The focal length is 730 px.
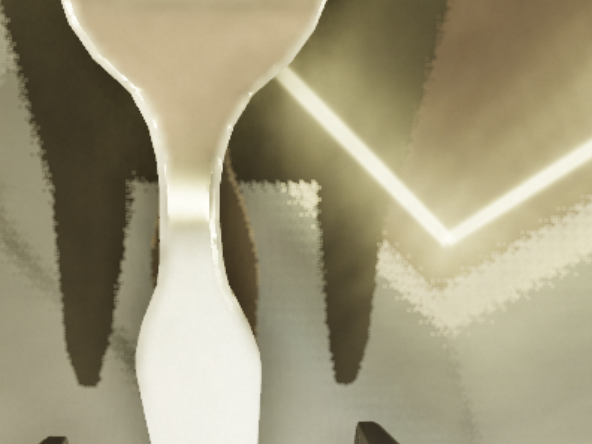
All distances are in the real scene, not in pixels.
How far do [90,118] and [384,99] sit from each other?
33 millimetres

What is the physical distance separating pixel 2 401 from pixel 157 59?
70mm

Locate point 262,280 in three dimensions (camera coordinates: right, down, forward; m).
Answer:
(-0.005, 0.008, 0.099)

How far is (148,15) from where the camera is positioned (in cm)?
6.7

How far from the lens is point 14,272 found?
0.095 meters

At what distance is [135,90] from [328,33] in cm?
2.2

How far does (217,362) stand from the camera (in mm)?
91

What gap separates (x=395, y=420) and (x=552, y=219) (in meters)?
0.044

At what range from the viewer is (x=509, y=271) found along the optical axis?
10.0 cm

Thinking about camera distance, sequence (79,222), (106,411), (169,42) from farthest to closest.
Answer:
(106,411), (79,222), (169,42)

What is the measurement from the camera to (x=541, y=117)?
0.086 meters

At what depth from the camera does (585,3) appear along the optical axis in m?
0.078

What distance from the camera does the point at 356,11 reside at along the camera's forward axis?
0.252 ft

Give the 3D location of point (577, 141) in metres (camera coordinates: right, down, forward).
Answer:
(0.033, -0.009, 0.088)

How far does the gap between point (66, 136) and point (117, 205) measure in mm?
11

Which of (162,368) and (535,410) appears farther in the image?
(535,410)

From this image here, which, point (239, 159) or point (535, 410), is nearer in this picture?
point (239, 159)

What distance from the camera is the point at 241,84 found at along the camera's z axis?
70 millimetres

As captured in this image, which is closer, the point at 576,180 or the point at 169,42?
the point at 169,42

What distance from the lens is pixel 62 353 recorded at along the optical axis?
10.5 centimetres

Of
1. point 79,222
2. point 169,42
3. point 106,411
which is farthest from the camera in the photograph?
point 106,411

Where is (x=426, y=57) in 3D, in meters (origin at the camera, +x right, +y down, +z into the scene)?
(0.014, -0.018, 0.080)

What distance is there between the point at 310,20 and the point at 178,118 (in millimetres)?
15
